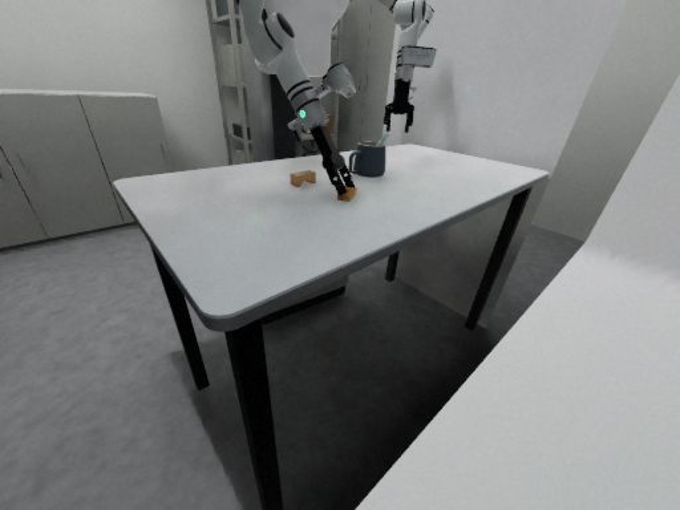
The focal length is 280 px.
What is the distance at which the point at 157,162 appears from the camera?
200.1 cm

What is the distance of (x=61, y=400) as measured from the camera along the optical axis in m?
0.963

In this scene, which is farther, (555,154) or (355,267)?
(555,154)

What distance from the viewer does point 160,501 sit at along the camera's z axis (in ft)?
2.453

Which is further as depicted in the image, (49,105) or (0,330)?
(49,105)

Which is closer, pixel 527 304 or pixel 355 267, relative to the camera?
pixel 355 267

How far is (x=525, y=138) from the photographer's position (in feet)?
3.348

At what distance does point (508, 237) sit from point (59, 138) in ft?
7.918

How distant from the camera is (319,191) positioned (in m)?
0.667

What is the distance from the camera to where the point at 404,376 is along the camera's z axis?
1116 millimetres

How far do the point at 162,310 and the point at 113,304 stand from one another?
0.248 m

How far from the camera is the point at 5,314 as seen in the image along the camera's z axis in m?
1.285

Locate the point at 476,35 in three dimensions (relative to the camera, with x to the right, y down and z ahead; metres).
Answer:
(0.497, -0.802, 1.035)

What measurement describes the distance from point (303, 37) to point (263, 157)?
1.412ft

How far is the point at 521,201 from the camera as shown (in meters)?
1.027

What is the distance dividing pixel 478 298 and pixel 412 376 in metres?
0.467

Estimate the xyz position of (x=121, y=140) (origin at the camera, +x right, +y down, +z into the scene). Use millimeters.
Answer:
(-1404, -738, 1823)
